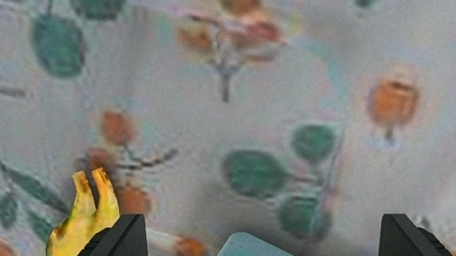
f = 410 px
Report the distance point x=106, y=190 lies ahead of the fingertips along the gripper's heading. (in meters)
0.091 meters along the approach axis.
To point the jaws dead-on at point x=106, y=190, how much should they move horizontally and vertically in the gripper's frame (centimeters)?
Move 9.3 centimeters to the left and 1.7 centimeters down.
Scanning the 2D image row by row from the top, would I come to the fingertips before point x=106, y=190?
No.
